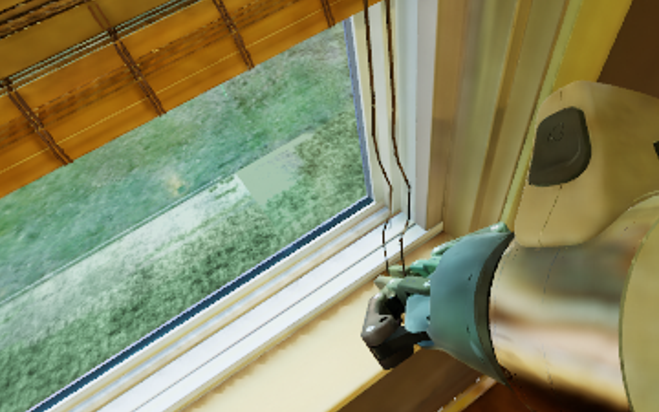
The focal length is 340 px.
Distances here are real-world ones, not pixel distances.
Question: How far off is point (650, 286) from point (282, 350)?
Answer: ~34.5 cm

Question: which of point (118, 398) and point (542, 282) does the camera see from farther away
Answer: Point (118, 398)

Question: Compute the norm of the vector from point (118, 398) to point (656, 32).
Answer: ~60.5 cm

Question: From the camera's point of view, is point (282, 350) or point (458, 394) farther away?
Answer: Point (458, 394)

